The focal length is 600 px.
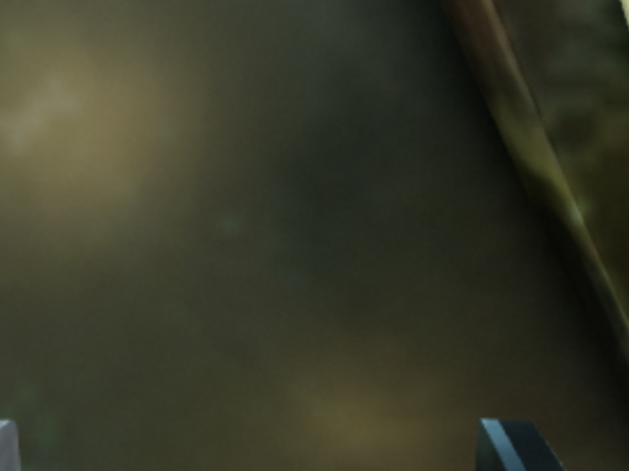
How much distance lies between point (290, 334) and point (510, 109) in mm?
94

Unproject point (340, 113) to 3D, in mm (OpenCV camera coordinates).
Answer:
(8, -35, 171)

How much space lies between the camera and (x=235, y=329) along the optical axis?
7.53 inches

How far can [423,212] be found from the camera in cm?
17.9

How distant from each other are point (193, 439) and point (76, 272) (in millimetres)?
67

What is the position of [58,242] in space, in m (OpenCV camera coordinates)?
(-0.077, 0.002, 0.185)

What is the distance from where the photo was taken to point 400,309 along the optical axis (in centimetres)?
18.8

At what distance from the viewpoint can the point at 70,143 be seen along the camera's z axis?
6.93 inches

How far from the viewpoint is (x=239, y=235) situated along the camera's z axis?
182 millimetres

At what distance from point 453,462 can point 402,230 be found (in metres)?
0.083

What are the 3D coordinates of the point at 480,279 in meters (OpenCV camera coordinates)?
(0.051, 0.013, 0.184)

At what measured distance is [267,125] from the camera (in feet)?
0.567

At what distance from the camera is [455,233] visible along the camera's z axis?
0.592 feet

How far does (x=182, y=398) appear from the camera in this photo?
19.9 centimetres

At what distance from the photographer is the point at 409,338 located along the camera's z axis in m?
0.191

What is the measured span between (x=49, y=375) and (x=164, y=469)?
0.049m
